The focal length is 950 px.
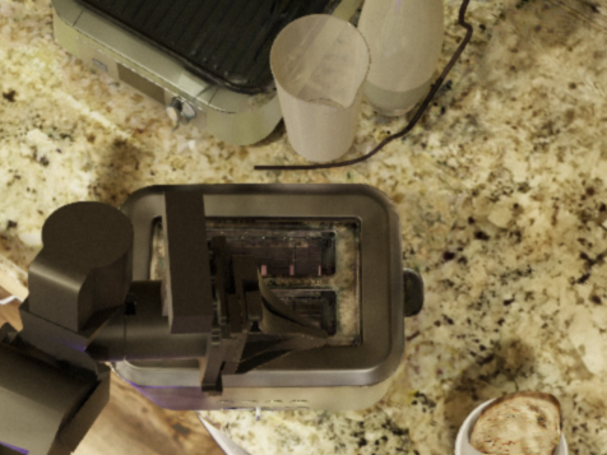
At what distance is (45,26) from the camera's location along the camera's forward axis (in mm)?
1137

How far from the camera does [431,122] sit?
108.8 cm

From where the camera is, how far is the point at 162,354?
0.66 m

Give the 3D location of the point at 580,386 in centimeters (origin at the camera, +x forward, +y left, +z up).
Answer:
(99.5, -29.0, -16.7)

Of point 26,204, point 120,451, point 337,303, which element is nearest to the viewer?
point 337,303

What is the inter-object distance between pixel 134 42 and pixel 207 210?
0.917 feet

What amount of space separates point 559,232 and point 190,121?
42.7 centimetres

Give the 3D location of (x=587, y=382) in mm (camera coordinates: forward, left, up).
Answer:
(996, -297, -163)

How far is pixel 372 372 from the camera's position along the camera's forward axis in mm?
807

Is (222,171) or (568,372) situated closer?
(568,372)

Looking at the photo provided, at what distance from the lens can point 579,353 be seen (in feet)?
3.30

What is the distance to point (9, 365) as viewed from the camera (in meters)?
0.60

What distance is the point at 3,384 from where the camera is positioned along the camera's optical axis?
59.1 centimetres

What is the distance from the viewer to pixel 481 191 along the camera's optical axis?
41.81 inches

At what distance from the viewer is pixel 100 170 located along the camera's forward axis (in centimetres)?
108.0

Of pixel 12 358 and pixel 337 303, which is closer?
pixel 12 358

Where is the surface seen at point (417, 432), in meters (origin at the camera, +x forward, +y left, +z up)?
(0.984, -0.118, -0.212)

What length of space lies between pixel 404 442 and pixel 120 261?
489mm

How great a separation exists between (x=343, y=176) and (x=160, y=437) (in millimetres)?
997

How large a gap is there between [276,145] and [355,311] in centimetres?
31.1

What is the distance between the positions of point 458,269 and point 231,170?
0.28 m

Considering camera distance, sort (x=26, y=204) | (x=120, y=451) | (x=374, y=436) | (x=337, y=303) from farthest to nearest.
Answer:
(x=120, y=451) → (x=26, y=204) → (x=374, y=436) → (x=337, y=303)

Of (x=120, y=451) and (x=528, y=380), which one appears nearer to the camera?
(x=528, y=380)
